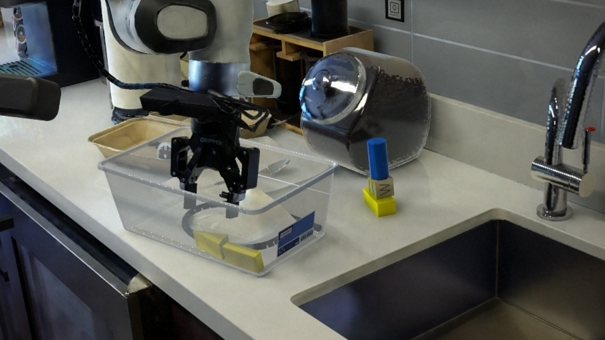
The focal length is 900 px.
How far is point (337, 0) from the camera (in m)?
1.624
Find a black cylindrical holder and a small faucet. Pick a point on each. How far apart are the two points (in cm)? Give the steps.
Black cylindrical holder: at (327, 23), depth ≈ 163.8 cm
Small faucet: at (586, 183), depth ≈ 128.3 cm
Offset across the image ≈ 44.5 cm
Depth offset = 163.8 - 128.3 = 35.5 cm
Straight-line distance = √(offset across the image² + depth offset²) = √(44.5² + 35.5²) = 56.9 cm
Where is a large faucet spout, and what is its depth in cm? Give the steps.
Location: (568, 134)
Edges: (565, 147), (601, 23)
Size in the image = √((601 - 565)² + (147 - 23)²) = 129 px
Actual size ≈ 14.4 cm
Distance = focal length × actual size / size in the image = 900 × 14.4 / 129 = 100.5 cm
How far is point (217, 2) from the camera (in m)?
1.214
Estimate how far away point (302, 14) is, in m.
1.743
